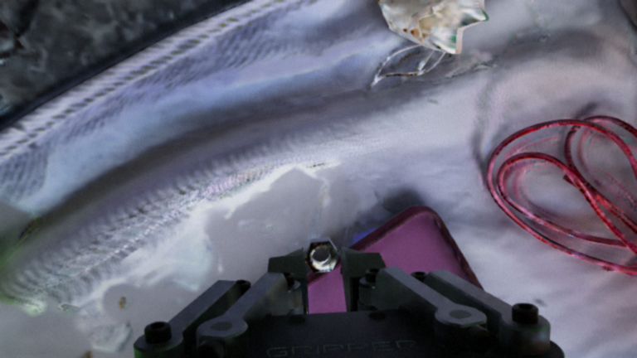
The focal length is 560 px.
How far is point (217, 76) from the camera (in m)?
0.259
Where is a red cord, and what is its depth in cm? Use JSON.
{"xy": [590, 194], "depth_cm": 28.7}
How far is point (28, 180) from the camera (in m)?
0.256
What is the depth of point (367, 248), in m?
0.276
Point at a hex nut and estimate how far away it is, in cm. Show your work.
Position in the image: (320, 268)
Endpoints: (320, 237), (323, 271)
Span in pixels = √((323 - 320)² + (271 - 237)²) = 34 px
Actual span ≈ 1.4 cm
Distance = focal length × actual span / span in pixels = 560 × 1.4 / 34 = 23.1 cm
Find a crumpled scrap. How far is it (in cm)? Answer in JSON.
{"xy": [444, 32], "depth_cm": 25.5}
